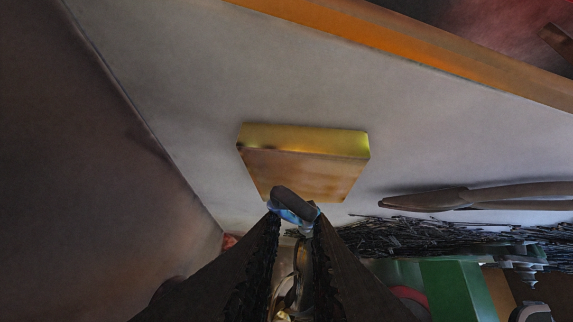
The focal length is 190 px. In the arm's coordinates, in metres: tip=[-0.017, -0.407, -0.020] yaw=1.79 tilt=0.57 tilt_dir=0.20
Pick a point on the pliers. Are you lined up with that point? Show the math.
Pliers: at (471, 199)
Where the gripper would land: (299, 171)
Error right in the picture ≈ 0.131 m
Error up in the picture ≈ -0.037 m
Picture right, in the arm's axes = (cos(yaw), sin(yaw)) = (cos(1.79), sin(1.79)) = (-0.217, 0.976)
Picture up, in the arm's axes = (-sin(yaw), cos(yaw)) = (-0.976, -0.217)
Move = error right * picture right + error up * picture up = 0.131 * (-0.217, 0.976) + (-0.037) * (-0.976, -0.217) = (0.008, 0.136) m
New position = tip + move = (-0.017, -0.407) + (0.008, 0.136) = (-0.009, -0.271) m
Distance to move = sqrt(0.008^2 + 0.136^2) = 0.136 m
Lined up (within 0.02 m)? 0.136 >= 0.02, so no
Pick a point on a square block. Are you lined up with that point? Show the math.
Square block: at (332, 159)
Where the gripper would land: (299, 171)
Error right in the picture ≈ 0.017 m
Error up in the picture ≈ 0.016 m
Picture right, in the arm's axes = (cos(yaw), sin(yaw)) = (cos(1.79), sin(1.79)) = (-0.217, 0.976)
Picture up, in the arm's axes = (-sin(yaw), cos(yaw)) = (-0.976, -0.217)
Move = error right * picture right + error up * picture up = 0.017 * (-0.217, 0.976) + 0.016 * (-0.976, -0.217) = (-0.019, 0.013) m
New position = tip + move = (-0.017, -0.407) + (-0.019, 0.013) = (-0.036, -0.394) m
Distance to move = sqrt((-0.019)^2 + 0.013^2) = 0.023 m
Lined up (within 0.02 m)? 0.023 >= 0.02, so no
